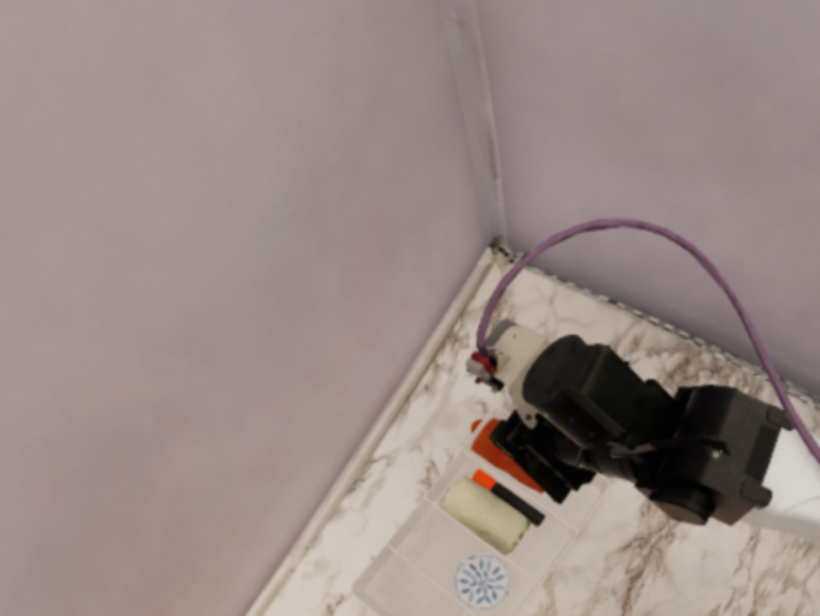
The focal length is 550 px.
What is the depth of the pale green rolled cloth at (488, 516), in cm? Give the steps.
Physical span ≈ 10.6 cm
Opposite edges: (448, 487), (519, 539)
Apparent span = sqrt((519 - 448)^2 + (539 - 487)^2) = 88 px
Distance = focal length * physical span / apparent span = 550 * 10.6 / 88 = 66.2 cm
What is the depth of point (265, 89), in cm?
34.0
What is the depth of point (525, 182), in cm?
66.4
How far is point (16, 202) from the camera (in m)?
0.233
